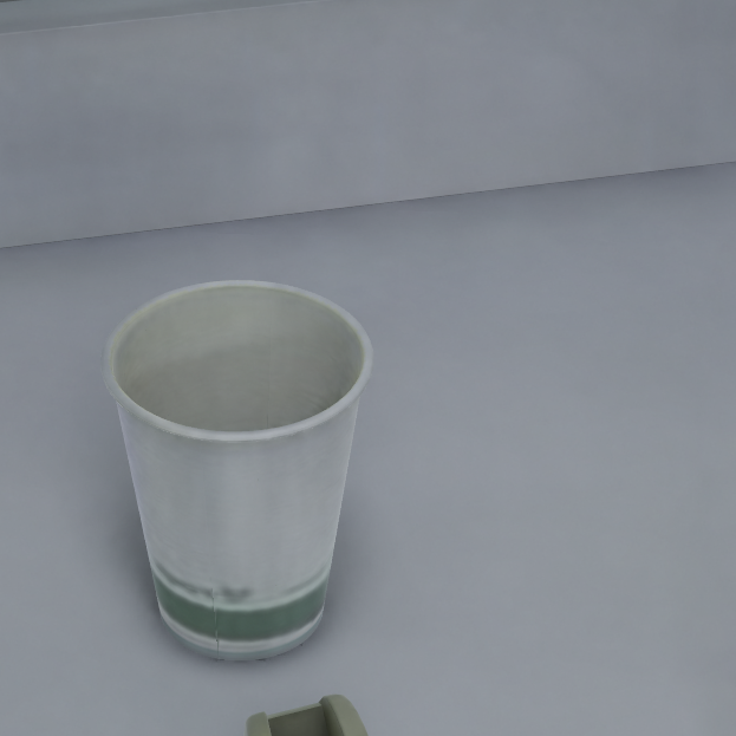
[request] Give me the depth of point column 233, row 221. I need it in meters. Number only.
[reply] 1.38
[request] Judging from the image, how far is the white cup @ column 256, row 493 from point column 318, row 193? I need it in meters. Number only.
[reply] 0.30
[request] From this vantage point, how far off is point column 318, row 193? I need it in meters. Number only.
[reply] 1.38
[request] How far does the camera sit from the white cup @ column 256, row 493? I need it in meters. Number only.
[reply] 1.10
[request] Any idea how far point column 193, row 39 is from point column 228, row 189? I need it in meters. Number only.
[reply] 0.07
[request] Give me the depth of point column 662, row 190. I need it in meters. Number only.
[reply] 1.40
